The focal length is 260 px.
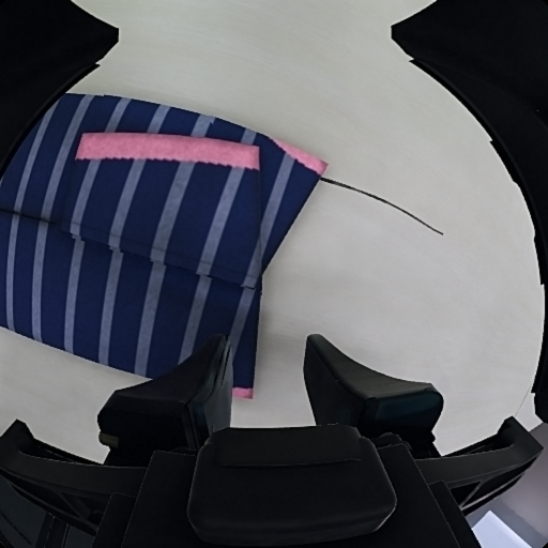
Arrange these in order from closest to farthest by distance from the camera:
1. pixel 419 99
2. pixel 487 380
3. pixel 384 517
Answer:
pixel 384 517
pixel 419 99
pixel 487 380

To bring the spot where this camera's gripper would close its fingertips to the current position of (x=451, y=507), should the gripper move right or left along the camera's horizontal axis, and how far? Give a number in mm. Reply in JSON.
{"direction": "right", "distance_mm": 30}

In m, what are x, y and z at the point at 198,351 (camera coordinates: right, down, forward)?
(-0.029, 0.030, 0.095)

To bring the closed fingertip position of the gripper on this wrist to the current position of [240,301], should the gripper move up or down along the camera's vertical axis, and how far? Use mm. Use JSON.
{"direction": "up", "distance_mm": 21}

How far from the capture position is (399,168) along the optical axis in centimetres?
17.7

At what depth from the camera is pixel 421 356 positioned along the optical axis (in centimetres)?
21.7

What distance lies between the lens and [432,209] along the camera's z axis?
0.628 feet

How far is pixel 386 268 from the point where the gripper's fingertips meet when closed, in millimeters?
118

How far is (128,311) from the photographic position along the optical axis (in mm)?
138

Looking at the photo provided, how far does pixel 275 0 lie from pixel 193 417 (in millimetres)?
261

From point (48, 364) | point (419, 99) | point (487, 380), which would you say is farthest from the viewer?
point (487, 380)

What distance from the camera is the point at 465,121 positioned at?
19.0 cm

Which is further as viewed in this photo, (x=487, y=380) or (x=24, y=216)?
(x=487, y=380)

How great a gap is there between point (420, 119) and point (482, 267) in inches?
6.55

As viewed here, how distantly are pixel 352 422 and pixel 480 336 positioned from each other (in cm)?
29.5

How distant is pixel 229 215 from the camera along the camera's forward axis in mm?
135

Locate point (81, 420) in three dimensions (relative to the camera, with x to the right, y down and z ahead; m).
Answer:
(-0.151, 0.115, 0.147)

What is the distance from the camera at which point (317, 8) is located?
0.448 ft

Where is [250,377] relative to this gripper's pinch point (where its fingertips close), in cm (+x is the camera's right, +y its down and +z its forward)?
(-1.2, 3.1, 4.2)

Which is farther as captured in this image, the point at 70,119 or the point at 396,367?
the point at 396,367

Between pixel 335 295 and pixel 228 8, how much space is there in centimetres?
23.2

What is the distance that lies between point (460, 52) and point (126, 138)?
5.92 inches

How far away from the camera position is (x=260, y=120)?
0.15 m

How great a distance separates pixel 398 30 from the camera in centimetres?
0.9

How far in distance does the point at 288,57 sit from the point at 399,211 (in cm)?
14.1

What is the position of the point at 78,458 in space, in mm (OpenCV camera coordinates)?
(-56, 53, 48)
